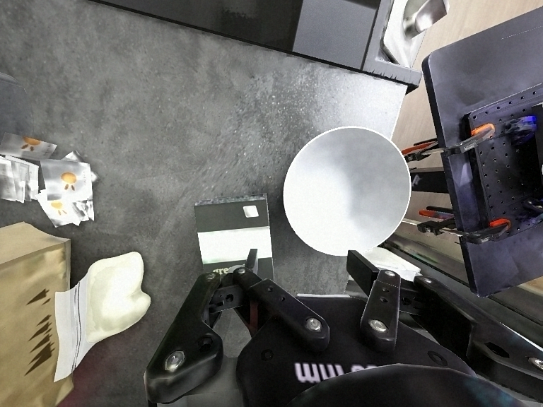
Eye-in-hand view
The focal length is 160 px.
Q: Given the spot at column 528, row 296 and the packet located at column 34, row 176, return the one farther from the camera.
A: spot at column 528, row 296
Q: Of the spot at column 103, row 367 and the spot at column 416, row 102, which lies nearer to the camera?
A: spot at column 103, row 367
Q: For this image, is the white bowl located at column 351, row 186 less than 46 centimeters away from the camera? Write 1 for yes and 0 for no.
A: 1
